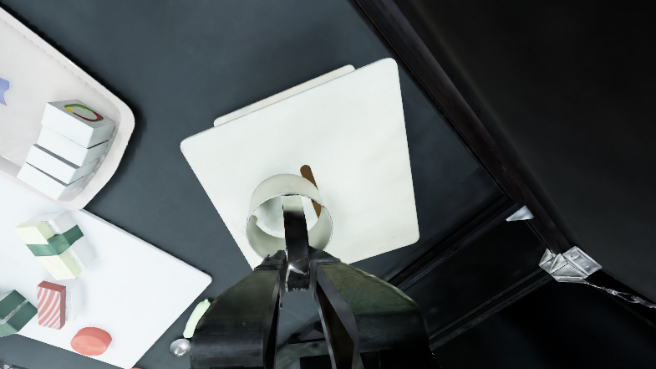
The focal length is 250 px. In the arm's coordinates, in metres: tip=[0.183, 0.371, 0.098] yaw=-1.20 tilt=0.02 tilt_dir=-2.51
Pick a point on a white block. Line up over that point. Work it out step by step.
White block: pixel (63, 143)
Where the gripper would land: (289, 204)
Error right in the image: about -0.202 m
Error up in the image: about 0.035 m
Image right, in the arm's axes = (cos(yaw), sin(yaw)) = (cos(-1.20), sin(-1.20)) = (0.362, -0.932)
Image up, in the arm's axes = (-sin(yaw), cos(yaw)) = (0.932, 0.362)
Move = error right * image right + error up * image up = -0.202 * (0.362, -0.932) + 0.035 * (0.932, 0.362) = (-0.041, 0.201) m
Goal = tip + move = (0.183, 0.371) + (-0.041, 0.201) = (0.142, 0.572) m
Distance to move = sqrt((-0.041)^2 + 0.201^2) = 0.205 m
Lined up already (within 0.02 m)? 0.205 >= 0.02, so no
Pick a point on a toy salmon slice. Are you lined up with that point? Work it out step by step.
Toy salmon slice: pixel (56, 308)
Where the gripper would land: (289, 204)
Error right in the image: about -0.300 m
Error up in the image: about -0.176 m
Image right, in the arm's axes = (cos(yaw), sin(yaw)) = (cos(-1.20), sin(-1.20)) = (0.362, -0.932)
Image up, in the arm's axes = (-sin(yaw), cos(yaw)) = (0.932, 0.362)
Move = error right * image right + error up * image up = -0.300 * (0.362, -0.932) + (-0.176) * (0.932, 0.362) = (-0.273, 0.216) m
Goal = tip + move = (0.183, 0.371) + (-0.273, 0.216) = (-0.090, 0.587) m
Distance to move = sqrt((-0.273)^2 + 0.216^2) = 0.348 m
Lined up (within 0.02 m)? 0.348 >= 0.02, so no
